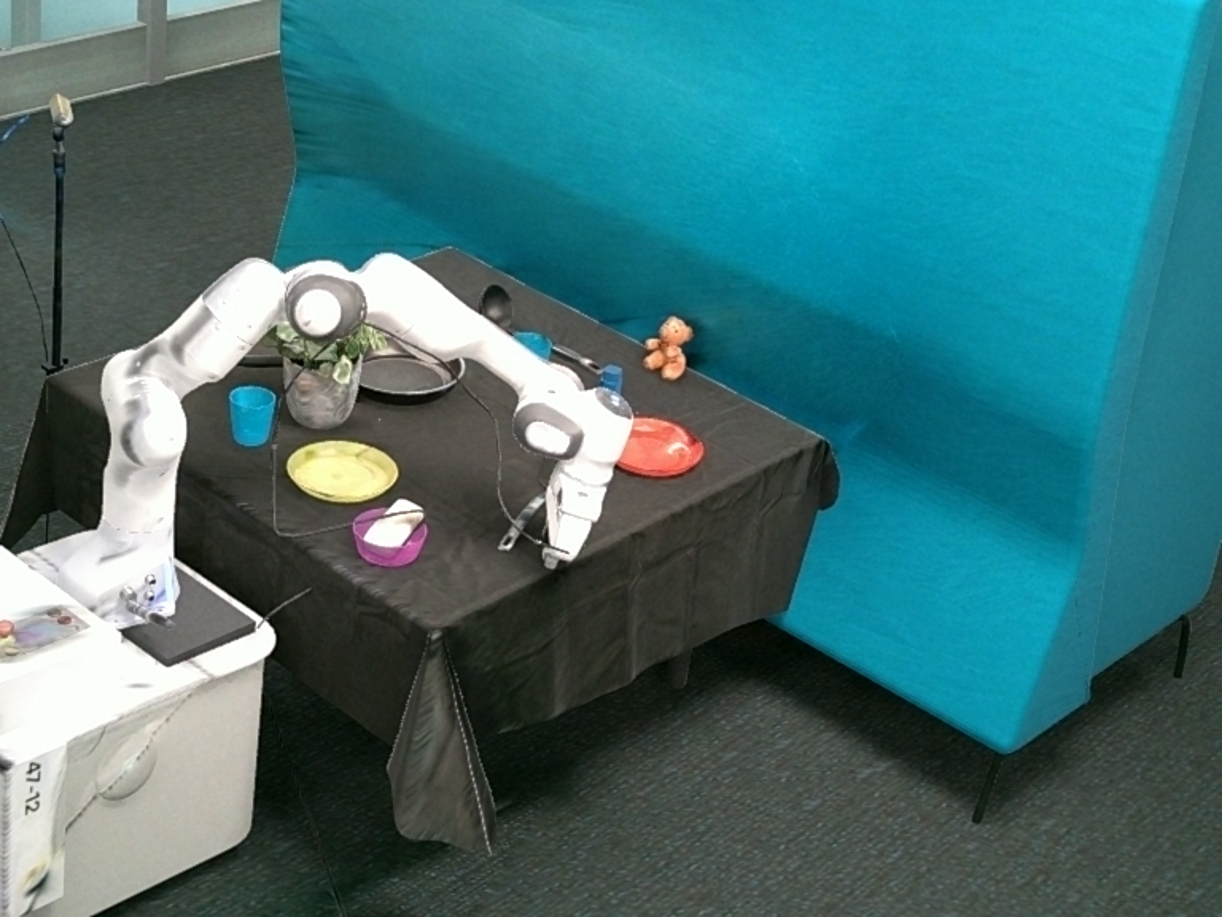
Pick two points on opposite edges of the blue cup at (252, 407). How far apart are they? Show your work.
Real span ~ 10.2 cm
Edges: (252, 387), (252, 445)
Span in pixels = 445 - 387 = 58 px
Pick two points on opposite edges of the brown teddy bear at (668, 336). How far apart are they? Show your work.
Real span ~ 9.8 cm
Edges: (661, 367), (673, 316)
Span in pixels = sqrt((673 - 661)**2 + (367 - 316)**2) = 52 px
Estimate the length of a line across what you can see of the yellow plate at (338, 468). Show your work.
Real span ~ 18.1 cm
Edges: (288, 471), (397, 471)
Span in pixels = 397 - 288 = 109 px
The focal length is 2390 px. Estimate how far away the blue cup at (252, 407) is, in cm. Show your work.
Depth = focal length * real span / span in pixels = 2390 * 10.2 / 58 = 420.3 cm
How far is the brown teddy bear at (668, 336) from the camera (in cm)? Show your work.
Depth = focal length * real span / span in pixels = 2390 * 9.8 / 52 = 450.4 cm
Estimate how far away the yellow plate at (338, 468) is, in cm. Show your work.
Depth = focal length * real span / span in pixels = 2390 * 18.1 / 109 = 396.9 cm
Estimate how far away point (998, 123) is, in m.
3.837
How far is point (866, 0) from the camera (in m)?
3.939
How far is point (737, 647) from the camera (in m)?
4.731
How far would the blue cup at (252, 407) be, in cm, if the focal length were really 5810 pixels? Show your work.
Depth = focal length * real span / span in pixels = 5810 * 10.2 / 58 = 1021.8 cm
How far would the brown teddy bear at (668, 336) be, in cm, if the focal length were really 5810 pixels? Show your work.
Depth = focal length * real span / span in pixels = 5810 * 9.8 / 52 = 1095.0 cm
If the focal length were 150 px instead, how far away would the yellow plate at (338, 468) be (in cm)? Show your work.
Depth = focal length * real span / span in pixels = 150 * 18.1 / 109 = 24.9 cm
